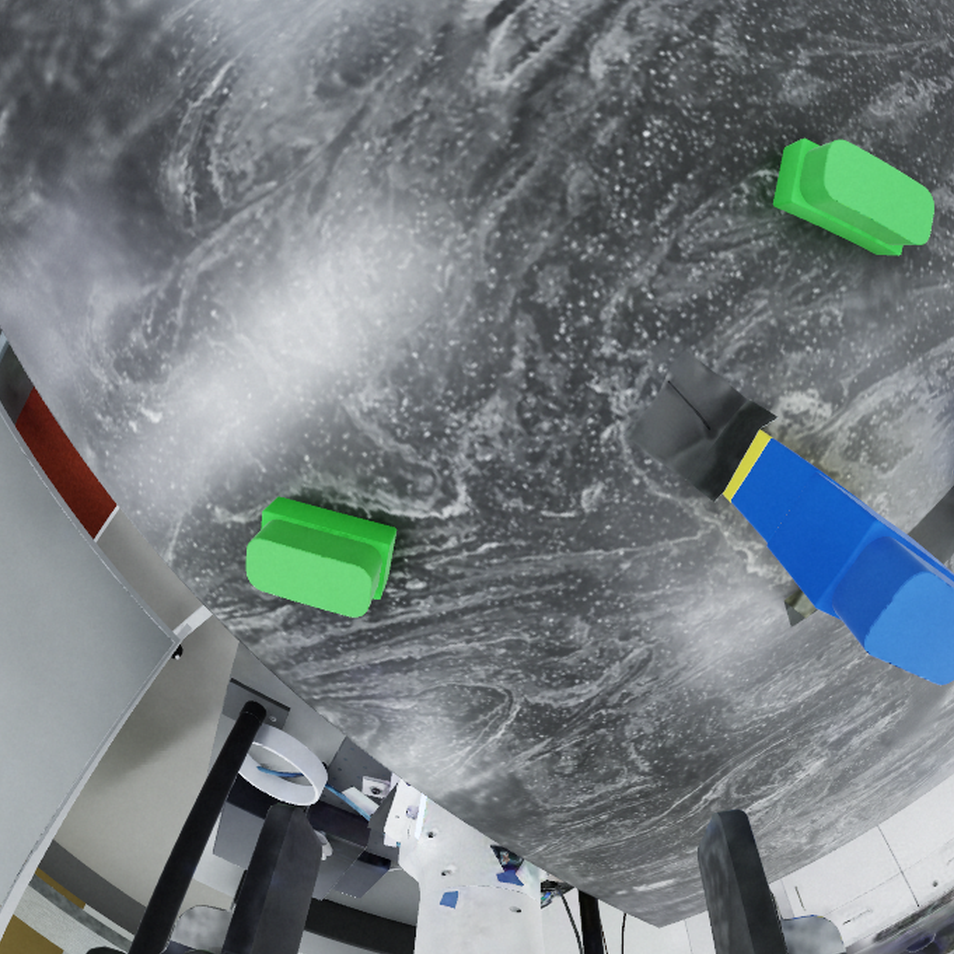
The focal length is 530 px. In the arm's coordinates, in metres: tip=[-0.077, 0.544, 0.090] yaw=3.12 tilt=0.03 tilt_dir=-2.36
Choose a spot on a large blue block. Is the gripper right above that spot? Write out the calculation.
Large blue block: at (766, 491)
Where the gripper would land: (512, 519)
Error right in the picture ~ 0.095 m
Error up in the picture ~ 0.036 m
Picture right, in the arm's axes = (cos(yaw), sin(yaw)) = (cos(3.12), sin(3.12)) = (-1.000, 0.022)
Picture up, in the arm's axes = (-sin(yaw), cos(yaw)) = (-0.022, -1.000)
Move = error right * picture right + error up * picture up = 0.095 * (-1.000, 0.022) + 0.036 * (-0.022, -1.000) = (-0.096, -0.034) m
New position = tip + move = (-0.077, 0.544) + (-0.096, -0.034) = (-0.173, 0.510) m
Length of the move = sqrt((-0.096)**2 + (-0.034)**2) = 0.102 m
Lined up (within 0.02 m)? 0.102 >= 0.02, so no
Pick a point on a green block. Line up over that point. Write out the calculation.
Green block: at (320, 541)
Where the gripper would land: (512, 519)
Error right in the picture ~ -0.085 m
Error up in the picture ~ 0.003 m
Picture right, in the arm's axes = (cos(yaw), sin(yaw)) = (cos(3.12), sin(3.12)) = (-1.000, 0.022)
Picture up, in the arm's axes = (-sin(yaw), cos(yaw)) = (-0.022, -1.000)
Move = error right * picture right + error up * picture up = -0.085 * (-1.000, 0.022) + 0.003 * (-0.022, -1.000) = (0.085, -0.005) m
New position = tip + move = (-0.077, 0.544) + (0.085, -0.005) = (0.008, 0.539) m
Length of the move = sqrt(0.085**2 + (-0.005)**2) = 0.085 m
Lined up before moving (within 0.02 m)? 0.085 >= 0.02, so no
